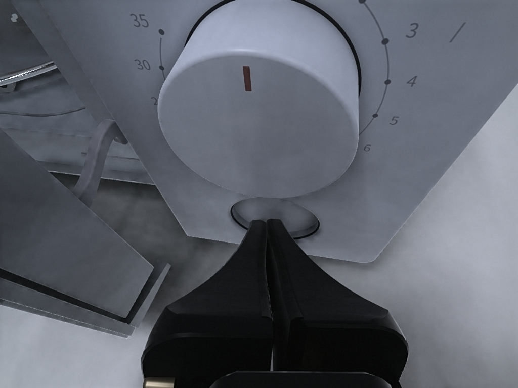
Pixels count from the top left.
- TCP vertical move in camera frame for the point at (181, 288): Down.
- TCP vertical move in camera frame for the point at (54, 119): Up.
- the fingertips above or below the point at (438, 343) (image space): Above.
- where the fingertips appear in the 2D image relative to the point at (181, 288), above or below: Above.
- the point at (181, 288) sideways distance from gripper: Left: 44 mm.
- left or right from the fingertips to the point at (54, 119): Left.
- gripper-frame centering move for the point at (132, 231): Left: 79 mm, down: 22 mm.
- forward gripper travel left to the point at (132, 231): 40 mm.
